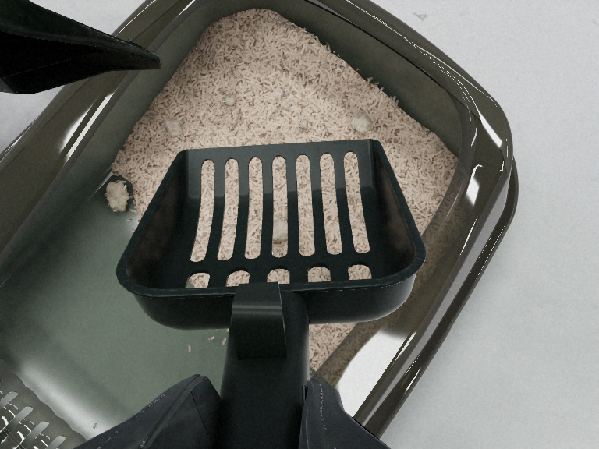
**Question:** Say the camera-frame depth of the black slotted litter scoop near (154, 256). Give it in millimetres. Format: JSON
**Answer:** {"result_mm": 213}

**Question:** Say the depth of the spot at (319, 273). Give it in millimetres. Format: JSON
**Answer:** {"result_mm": 364}

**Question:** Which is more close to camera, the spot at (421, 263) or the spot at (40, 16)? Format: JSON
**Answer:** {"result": "spot at (421, 263)"}

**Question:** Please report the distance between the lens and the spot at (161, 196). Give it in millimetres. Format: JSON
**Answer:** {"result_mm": 228}

